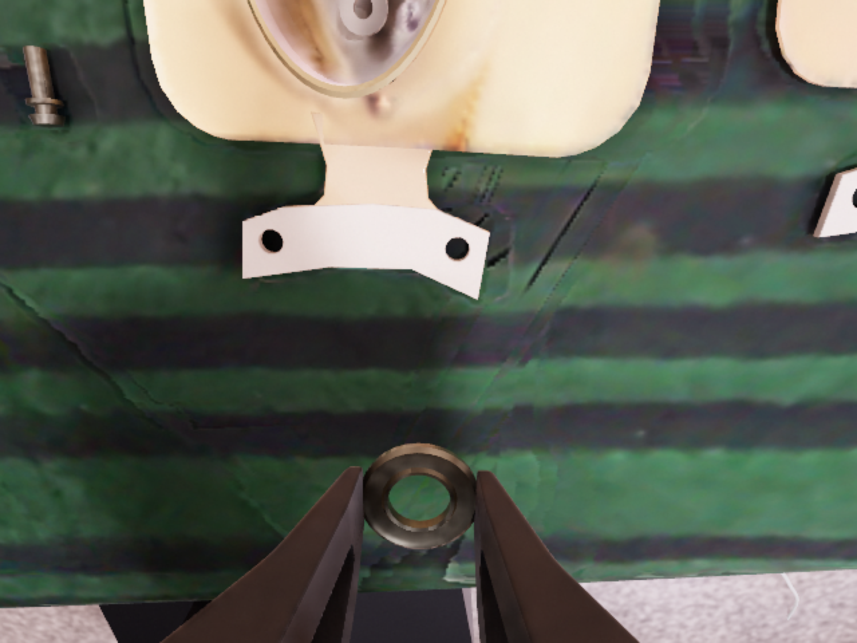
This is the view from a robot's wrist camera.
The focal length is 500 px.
(1) Tell me whether the bronze coloured screw at (46, 119) is left or right of the end effector. Tell me briefly.
Solution: Easy: left.
(2) Do the fingers need to come up or go down in the wrist cam's view to aim at the bronze coloured screw at (46, 119)? Tell me briefly.
Solution: It's up.
(3) Estimate depth: the bronze coloured screw at (46, 119). I need it in mm. Tell me briefly.
Solution: It's about 135 mm away.
